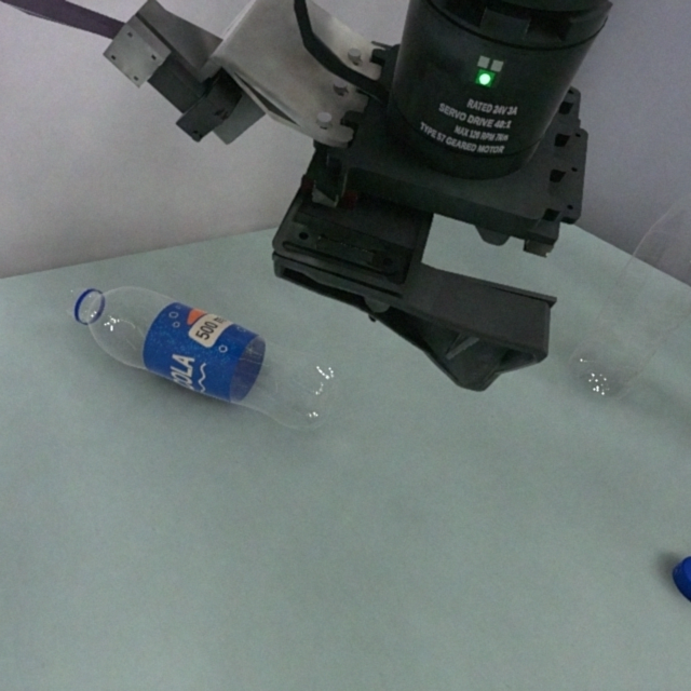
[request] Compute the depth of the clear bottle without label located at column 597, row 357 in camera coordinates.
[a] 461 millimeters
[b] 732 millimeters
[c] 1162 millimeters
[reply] a
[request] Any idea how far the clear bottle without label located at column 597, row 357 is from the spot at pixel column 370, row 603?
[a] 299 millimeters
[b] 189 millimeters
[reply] a
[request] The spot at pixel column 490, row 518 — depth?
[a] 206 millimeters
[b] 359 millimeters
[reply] b
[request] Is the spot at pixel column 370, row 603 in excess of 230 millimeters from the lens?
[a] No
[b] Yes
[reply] b
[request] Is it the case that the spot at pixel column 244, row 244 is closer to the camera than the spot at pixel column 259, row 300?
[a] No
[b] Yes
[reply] a
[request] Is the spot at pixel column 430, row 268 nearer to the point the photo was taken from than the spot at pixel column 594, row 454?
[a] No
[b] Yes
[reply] b
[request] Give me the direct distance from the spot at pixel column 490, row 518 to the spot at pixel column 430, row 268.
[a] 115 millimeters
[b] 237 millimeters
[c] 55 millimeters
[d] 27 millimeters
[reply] b
